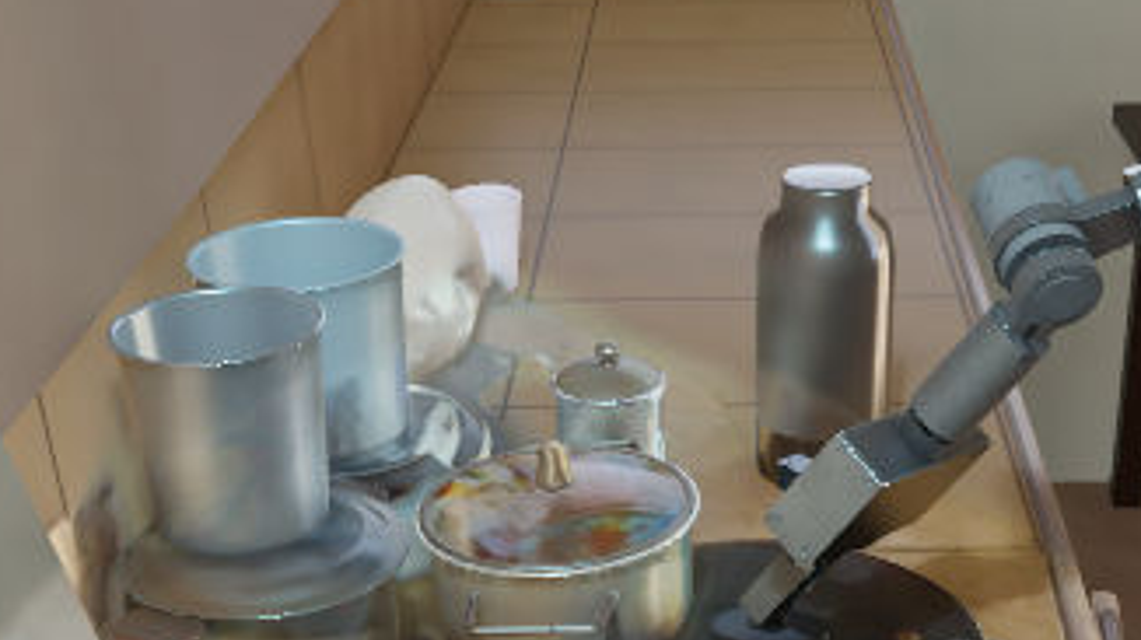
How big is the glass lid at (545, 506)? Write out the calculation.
Actual size ≈ 19.2 cm
Edge pixels: (416, 516), (696, 495)
Size in the image = sqrt((696 - 416)^2 + (516 - 495)^2) = 281 px
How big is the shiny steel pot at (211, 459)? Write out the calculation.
Actual size ≈ 18.6 cm
Edge pixels: (214, 287), (220, 555)
Size in the image = sqrt((220 - 214)^2 + (555 - 287)^2) = 268 px
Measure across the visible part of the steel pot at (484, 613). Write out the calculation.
Actual size ≈ 17.5 cm
Edge pixels: (437, 597), (692, 566)
Size in the image = sqrt((692 - 437)^2 + (597 - 566)^2) = 257 px
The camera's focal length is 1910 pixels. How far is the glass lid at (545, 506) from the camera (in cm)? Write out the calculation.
Distance = focal length * actual size / size in the image = 1910 * 19.2 / 281 = 130.5 cm
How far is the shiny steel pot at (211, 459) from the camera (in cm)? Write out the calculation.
Distance = focal length * actual size / size in the image = 1910 * 18.6 / 268 = 132.6 cm
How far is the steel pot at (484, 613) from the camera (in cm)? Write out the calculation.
Distance = focal length * actual size / size in the image = 1910 * 17.5 / 257 = 130.1 cm
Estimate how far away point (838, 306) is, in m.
1.492
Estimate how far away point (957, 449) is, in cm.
121.5
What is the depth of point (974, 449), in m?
1.228
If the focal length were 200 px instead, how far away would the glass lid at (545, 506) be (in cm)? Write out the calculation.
Distance = focal length * actual size / size in the image = 200 * 19.2 / 281 = 13.7 cm
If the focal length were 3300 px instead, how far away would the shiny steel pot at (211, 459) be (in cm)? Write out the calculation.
Distance = focal length * actual size / size in the image = 3300 * 18.6 / 268 = 229.0 cm
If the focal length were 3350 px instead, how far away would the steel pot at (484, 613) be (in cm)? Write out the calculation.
Distance = focal length * actual size / size in the image = 3350 * 17.5 / 257 = 228.1 cm
